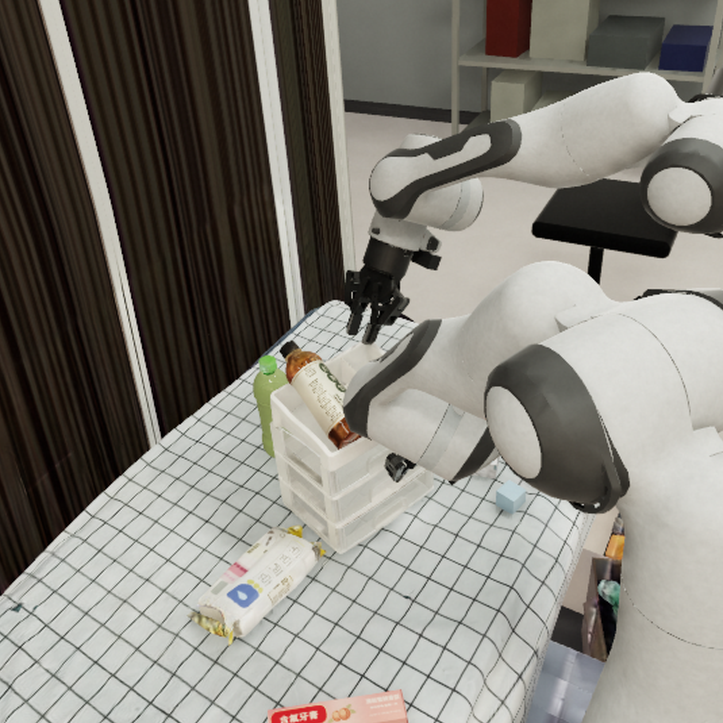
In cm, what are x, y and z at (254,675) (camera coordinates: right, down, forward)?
(-15.2, 44.2, 114.4)

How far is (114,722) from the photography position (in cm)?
109.8

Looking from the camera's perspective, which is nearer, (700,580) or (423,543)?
(700,580)

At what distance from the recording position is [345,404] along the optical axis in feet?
3.106

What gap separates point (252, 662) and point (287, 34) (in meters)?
1.391

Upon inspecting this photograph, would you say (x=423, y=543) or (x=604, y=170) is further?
(x=423, y=543)

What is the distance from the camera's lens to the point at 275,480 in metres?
1.445

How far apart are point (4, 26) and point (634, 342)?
114.5 centimetres

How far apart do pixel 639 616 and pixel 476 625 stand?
646mm

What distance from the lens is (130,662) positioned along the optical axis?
3.830 ft

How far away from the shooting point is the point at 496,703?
3.733 ft

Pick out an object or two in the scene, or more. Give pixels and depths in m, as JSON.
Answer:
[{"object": "red toothpaste box", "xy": [297, 722], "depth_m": 1.041}, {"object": "tea bottle", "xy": [331, 391], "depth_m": 1.203}, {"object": "white wipes package", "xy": [230, 602], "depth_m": 1.178}]

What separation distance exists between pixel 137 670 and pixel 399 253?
0.736 metres

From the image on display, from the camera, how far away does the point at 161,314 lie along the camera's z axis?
5.848 feet

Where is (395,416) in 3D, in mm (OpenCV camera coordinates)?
(38, 63, 916)

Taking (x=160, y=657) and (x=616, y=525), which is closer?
(x=160, y=657)

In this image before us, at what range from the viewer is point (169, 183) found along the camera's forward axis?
1.651 meters

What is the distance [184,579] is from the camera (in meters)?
1.280
